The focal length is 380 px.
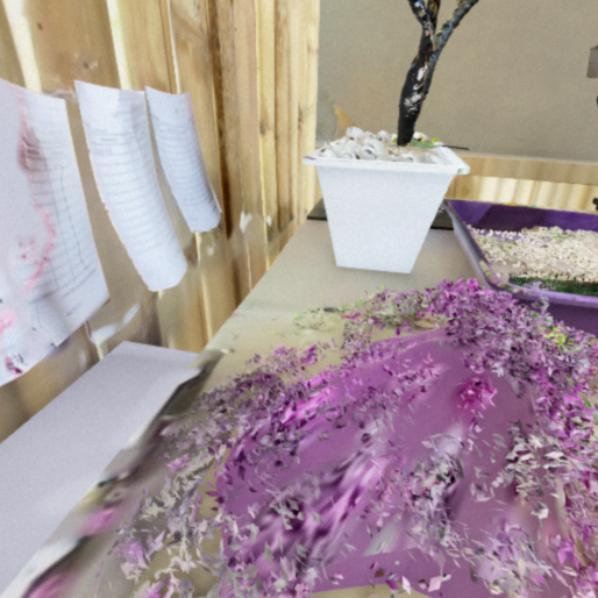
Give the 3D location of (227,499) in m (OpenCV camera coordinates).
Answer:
(-0.028, 0.081, 0.165)

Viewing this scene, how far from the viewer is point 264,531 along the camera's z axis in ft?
0.515

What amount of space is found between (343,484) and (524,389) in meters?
0.097

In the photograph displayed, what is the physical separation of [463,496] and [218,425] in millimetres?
115

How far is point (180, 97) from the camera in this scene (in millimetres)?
352

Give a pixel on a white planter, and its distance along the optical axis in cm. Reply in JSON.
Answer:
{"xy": [364, 193], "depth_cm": 35.0}

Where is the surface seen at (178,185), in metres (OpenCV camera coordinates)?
(-0.109, -0.106, 0.349)

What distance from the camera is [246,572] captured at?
13.4 cm

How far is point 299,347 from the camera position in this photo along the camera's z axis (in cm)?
27.9

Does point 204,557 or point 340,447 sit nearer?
point 204,557

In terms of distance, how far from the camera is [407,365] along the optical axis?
189 mm

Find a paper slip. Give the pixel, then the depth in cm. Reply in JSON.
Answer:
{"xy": [173, 148], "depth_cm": 34.5}

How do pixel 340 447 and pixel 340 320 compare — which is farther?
pixel 340 320

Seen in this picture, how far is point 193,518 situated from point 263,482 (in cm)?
3.1

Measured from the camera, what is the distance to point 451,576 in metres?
0.142

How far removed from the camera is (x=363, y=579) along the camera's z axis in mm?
148

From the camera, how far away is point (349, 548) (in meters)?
0.143

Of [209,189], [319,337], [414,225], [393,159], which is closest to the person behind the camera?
[319,337]

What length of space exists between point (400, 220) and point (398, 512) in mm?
271
